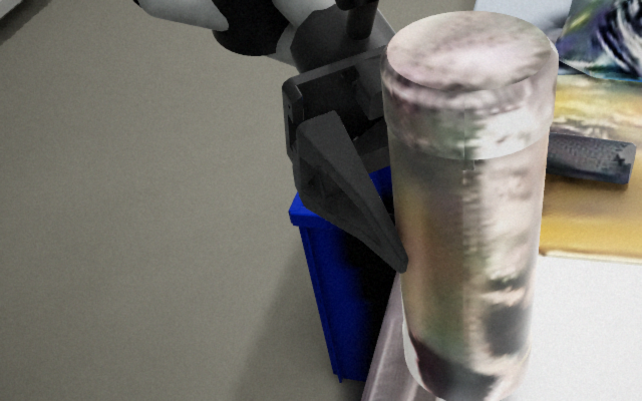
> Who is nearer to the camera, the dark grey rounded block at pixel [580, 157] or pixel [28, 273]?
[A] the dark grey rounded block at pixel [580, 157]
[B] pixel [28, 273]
A
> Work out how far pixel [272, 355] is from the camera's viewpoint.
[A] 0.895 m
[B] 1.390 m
B
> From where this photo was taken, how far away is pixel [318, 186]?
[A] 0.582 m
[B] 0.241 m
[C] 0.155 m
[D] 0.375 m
D
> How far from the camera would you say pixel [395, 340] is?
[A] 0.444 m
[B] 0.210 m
A
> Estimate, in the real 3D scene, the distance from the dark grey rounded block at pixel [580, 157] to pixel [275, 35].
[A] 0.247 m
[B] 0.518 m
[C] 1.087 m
A
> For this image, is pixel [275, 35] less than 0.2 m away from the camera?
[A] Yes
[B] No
B
